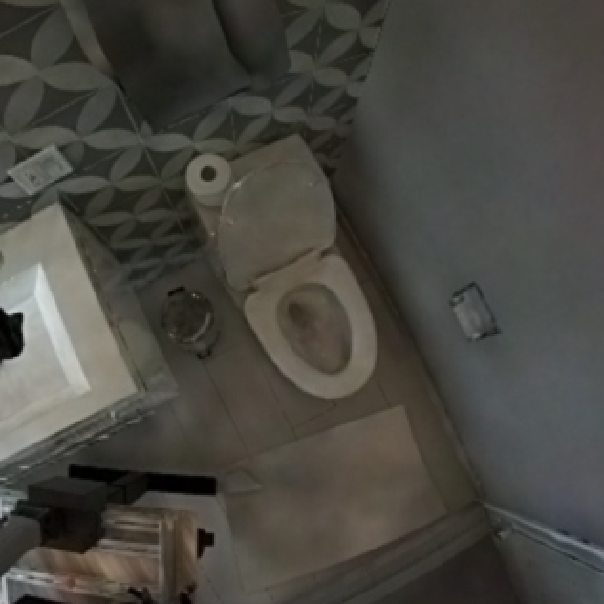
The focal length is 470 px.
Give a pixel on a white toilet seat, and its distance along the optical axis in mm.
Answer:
(283, 356), 1416 mm

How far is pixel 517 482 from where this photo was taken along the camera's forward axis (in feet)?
4.560

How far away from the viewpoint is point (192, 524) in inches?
39.78

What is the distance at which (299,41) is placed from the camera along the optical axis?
0.907 m

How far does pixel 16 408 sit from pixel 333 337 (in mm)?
997

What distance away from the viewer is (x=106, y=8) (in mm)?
496

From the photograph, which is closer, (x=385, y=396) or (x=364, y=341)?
(x=364, y=341)

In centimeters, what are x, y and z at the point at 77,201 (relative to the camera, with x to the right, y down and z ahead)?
(-54.7, -25.7, 103.6)

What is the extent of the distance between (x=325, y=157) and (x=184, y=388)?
3.374ft

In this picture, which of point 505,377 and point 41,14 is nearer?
point 41,14

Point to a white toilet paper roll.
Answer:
(218, 184)

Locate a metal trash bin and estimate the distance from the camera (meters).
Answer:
(197, 329), 1.543 meters

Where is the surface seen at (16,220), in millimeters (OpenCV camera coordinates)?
(-671, -206, 947)

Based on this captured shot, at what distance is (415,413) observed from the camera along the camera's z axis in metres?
1.834

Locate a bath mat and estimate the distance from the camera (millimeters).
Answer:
[331, 501], 1722 millimeters

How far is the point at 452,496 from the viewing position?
1.775 metres

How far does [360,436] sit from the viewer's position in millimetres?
1787

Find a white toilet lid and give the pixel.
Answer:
(278,192)

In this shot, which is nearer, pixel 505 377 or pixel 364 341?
pixel 505 377

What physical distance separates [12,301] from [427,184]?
112.0 centimetres

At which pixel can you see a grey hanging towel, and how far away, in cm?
(163, 33), 59.8 cm

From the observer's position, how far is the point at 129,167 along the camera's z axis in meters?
1.033

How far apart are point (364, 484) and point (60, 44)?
5.716 feet
